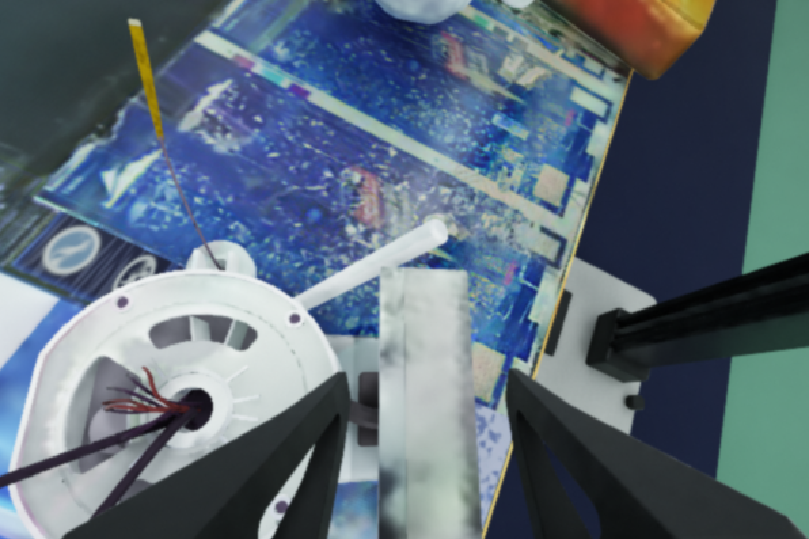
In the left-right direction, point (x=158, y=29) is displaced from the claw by 22.5 centimetres to the left.
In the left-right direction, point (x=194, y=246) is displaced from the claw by 17.0 centimetres to the left.
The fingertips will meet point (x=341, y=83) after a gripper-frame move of 7.6 centimetres to the left, 11.3 centimetres up and 28.3 centimetres forward.
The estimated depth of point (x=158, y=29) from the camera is 28.2 centimetres.
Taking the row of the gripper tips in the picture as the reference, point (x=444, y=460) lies below it.
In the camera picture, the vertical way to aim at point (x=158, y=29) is up.
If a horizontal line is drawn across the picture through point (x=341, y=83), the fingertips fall below it.
